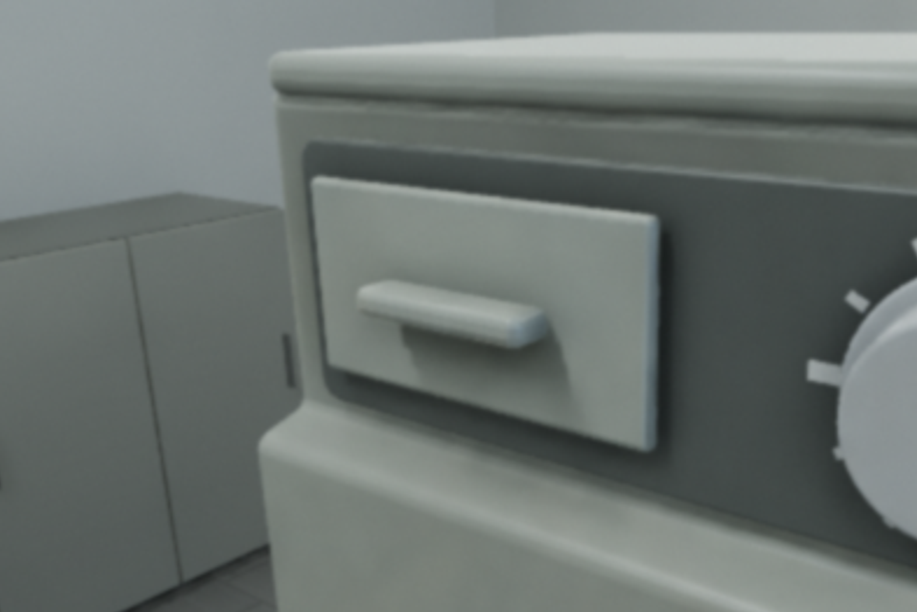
how wide the washing machine soap drawer at x=491, y=269 is in cm? Tell me briefly.
Answer:
The washing machine soap drawer at x=491, y=269: about 5.0 cm.
